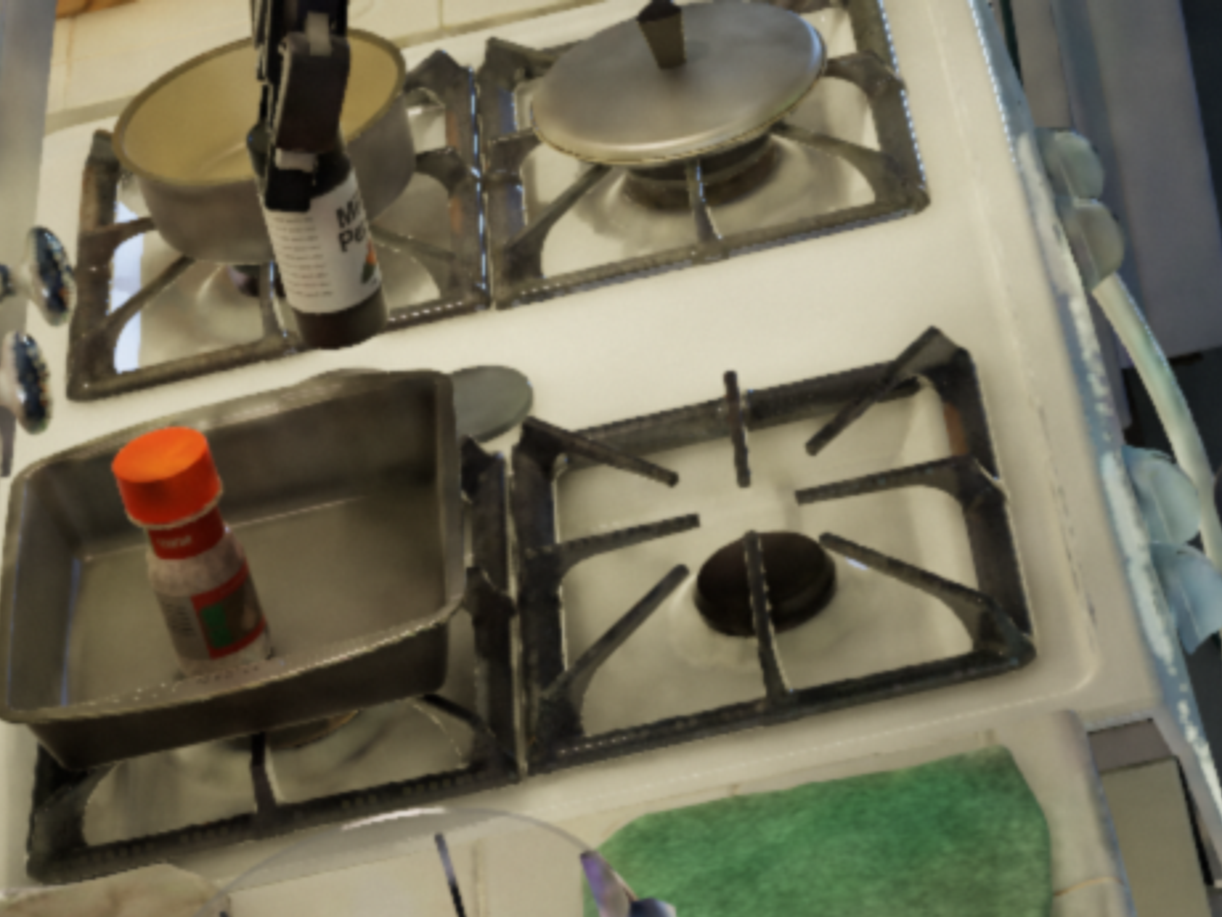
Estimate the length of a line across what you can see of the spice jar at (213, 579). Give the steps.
Actual size ~ 4.3 cm
Edge pixels: (156, 599), (248, 568)
Size in the image = sqrt((248 - 156)**2 + (599 - 568)**2) = 97 px
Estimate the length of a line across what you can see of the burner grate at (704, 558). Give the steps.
Actual size ~ 23.2 cm
Edge pixels: (517, 600), (1006, 492)
Size in the image = sqrt((1006 - 517)**2 + (600 - 492)**2) = 501 px
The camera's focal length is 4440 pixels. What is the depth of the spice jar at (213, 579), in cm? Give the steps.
Distance = focal length * actual size / size in the image = 4440 * 4.3 / 97 = 196.8 cm
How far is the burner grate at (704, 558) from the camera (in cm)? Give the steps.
Distance = focal length * actual size / size in the image = 4440 * 23.2 / 501 = 205.6 cm
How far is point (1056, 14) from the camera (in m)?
3.444
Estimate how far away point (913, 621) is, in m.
2.041
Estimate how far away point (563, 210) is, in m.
2.318
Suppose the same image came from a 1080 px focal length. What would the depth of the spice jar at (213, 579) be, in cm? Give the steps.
Distance = focal length * actual size / size in the image = 1080 * 4.3 / 97 = 47.9 cm
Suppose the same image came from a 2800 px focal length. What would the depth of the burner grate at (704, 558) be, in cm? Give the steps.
Distance = focal length * actual size / size in the image = 2800 * 23.2 / 501 = 129.7 cm
